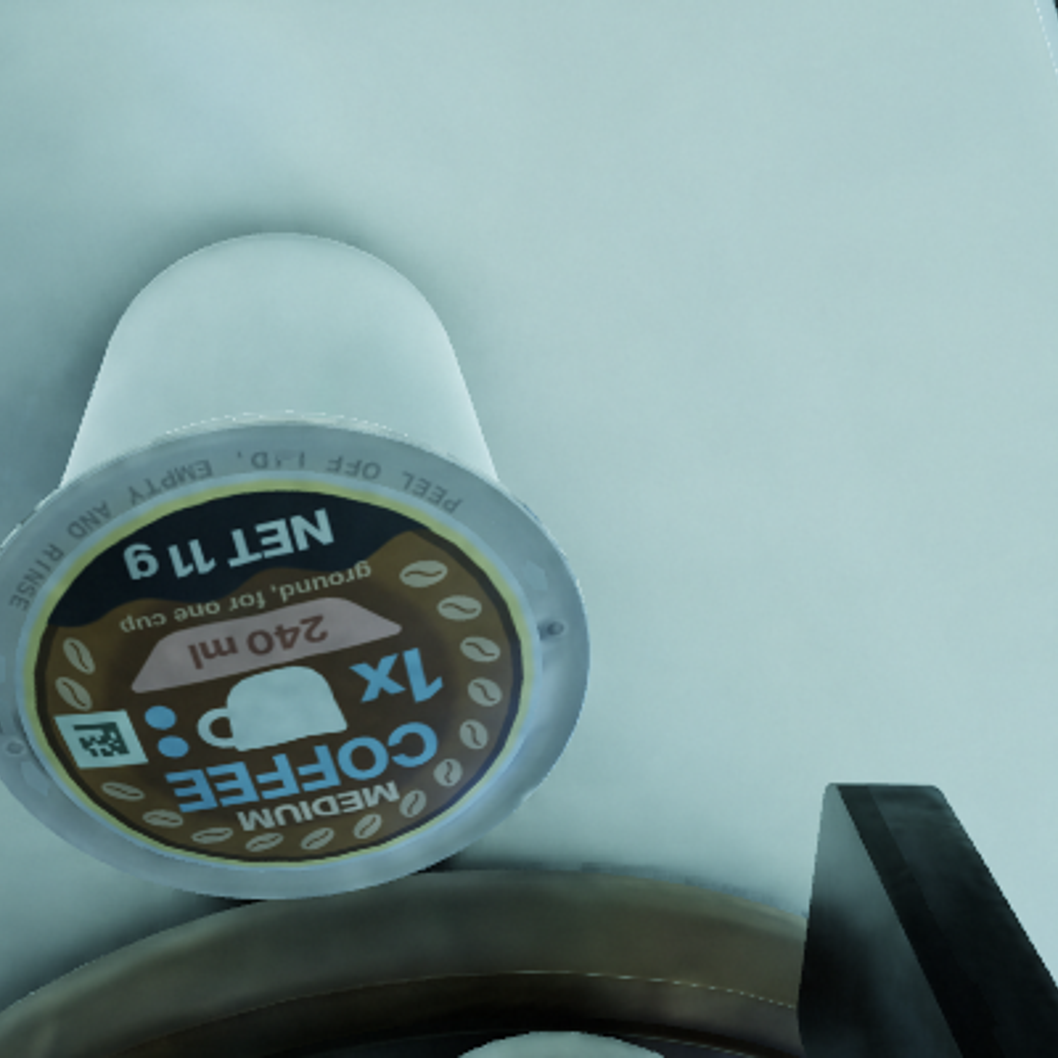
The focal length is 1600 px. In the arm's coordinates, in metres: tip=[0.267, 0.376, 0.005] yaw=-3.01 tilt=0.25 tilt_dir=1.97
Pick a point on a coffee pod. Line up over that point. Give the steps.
Coffee pod: pixel (252, 638)
Spot straight below the gripper: (278, 730)
Error right in the image ≈ -0.002 m
Error up in the image ≈ 0.009 m
Image right, in the arm's axes = (cos(yaw), sin(yaw)) = (cos(-3.01), sin(-3.01)) = (-0.991, -0.131)
Image up, in the arm's axes = (-sin(yaw), cos(yaw)) = (0.131, -0.991)
Move = error right × image right + error up × image up = -0.002 × (-0.991, -0.131) + 0.009 × (0.131, -0.991) = (0.003, -0.009) m
Target = tip + move = (0.267, 0.376) + (0.003, -0.009) = (0.270, 0.367) m
Distance to move = √(0.003² + (-0.009)²) = 0.009 m
Already lined up (within 0.02 m)? 0.009 < 0.02, so yes
